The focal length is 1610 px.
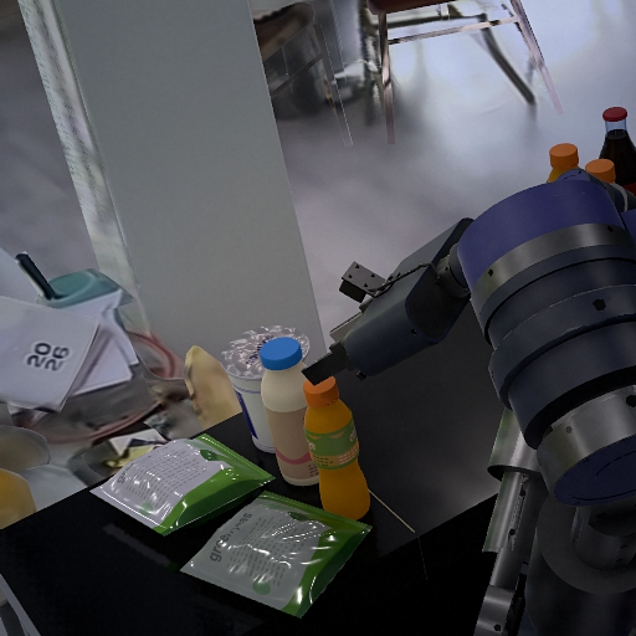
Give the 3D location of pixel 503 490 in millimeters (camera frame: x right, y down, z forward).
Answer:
(142, 132, 1231)

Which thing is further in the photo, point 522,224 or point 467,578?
point 467,578

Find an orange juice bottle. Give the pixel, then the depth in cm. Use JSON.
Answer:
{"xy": [338, 444], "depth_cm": 153.6}

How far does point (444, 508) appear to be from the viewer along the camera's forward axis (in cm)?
158.5

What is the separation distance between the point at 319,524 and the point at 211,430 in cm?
26.9

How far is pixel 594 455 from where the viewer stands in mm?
817

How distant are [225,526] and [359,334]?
11.92 inches

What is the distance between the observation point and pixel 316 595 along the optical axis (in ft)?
4.865

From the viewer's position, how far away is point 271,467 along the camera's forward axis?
1693 mm

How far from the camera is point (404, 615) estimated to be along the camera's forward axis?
1990mm

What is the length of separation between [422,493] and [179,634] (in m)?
0.284

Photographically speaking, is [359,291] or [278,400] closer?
[359,291]

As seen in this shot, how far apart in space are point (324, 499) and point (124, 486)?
0.216 metres

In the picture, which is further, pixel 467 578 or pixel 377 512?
pixel 467 578

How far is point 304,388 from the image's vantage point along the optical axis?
1.524 metres

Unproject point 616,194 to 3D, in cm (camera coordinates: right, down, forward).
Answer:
(23.8, -9.9, 128.3)

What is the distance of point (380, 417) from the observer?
1.731 m

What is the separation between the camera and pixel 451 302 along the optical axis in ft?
4.498
